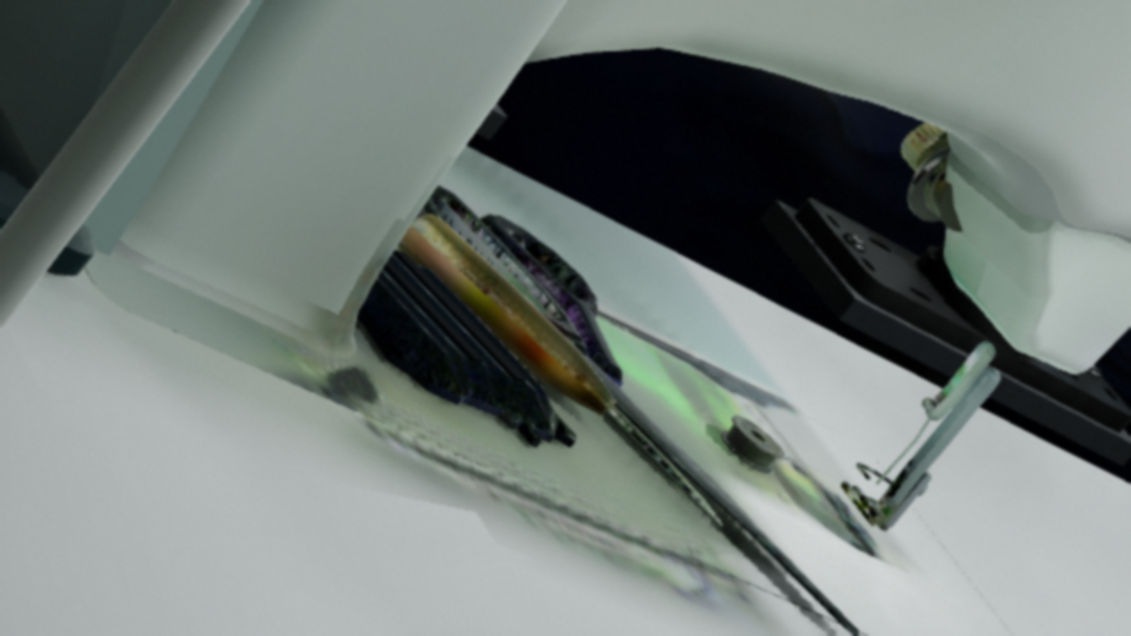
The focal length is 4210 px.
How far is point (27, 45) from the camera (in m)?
1.26
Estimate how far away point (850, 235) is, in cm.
188.5
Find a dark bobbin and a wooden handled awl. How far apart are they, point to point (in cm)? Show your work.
Dark bobbin: pixel (744, 444), depth ≈ 152.9 cm
Wooden handled awl: pixel (481, 294), depth ≈ 145.0 cm
Gap across the image ≈ 10.8 cm
Depth gap = 152.9 − 145.0 = 7.9 cm
Straight-line distance = √(gap across the image² + depth gap²) = √(10.8² + 7.9²) = 13.4 cm
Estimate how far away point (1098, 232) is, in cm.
149.2
